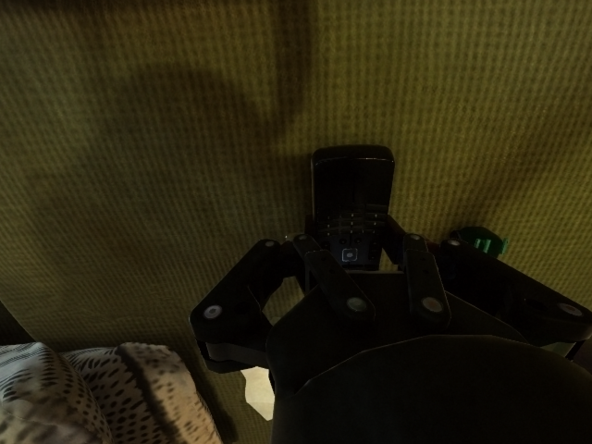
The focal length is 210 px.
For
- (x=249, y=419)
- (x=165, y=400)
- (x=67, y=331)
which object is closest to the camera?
(x=165, y=400)

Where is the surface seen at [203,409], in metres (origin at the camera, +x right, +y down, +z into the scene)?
(-0.096, 0.201, 0.236)

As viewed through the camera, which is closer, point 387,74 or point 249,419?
point 387,74

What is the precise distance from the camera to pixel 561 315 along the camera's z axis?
63 mm

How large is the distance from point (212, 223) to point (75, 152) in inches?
3.98

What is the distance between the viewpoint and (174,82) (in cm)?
14.3

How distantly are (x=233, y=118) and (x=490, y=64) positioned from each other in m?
0.170

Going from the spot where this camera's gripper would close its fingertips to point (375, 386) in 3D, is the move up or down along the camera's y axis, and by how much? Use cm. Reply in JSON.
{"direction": "down", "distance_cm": 2.5}

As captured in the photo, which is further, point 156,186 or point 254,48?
point 156,186

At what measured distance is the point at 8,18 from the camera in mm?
137

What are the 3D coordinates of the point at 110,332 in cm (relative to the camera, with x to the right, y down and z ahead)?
(-19.6, 11.9, 24.6)

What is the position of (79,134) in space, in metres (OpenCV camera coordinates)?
(-0.146, -0.060, 0.159)

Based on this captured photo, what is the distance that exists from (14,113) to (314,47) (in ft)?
0.656

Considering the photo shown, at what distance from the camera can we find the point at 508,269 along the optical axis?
0.282 feet

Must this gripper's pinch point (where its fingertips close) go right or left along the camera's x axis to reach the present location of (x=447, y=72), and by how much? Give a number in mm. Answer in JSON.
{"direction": "right", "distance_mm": 56}

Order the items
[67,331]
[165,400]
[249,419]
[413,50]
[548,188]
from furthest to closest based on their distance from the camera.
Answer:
1. [249,419]
2. [67,331]
3. [165,400]
4. [548,188]
5. [413,50]

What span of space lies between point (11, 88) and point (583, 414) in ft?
0.892

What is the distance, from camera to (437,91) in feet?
0.428

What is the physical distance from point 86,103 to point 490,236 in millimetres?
298

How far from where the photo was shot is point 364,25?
4.80 inches

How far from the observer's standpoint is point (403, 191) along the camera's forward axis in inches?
6.36

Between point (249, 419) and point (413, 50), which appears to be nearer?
point (413, 50)

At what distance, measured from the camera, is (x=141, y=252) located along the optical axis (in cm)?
19.9

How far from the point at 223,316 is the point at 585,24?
0.257 metres

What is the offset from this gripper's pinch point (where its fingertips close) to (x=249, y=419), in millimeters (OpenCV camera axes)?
(-107, 292, 154)

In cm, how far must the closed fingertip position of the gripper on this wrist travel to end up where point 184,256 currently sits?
14.7

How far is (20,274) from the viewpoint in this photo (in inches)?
8.47
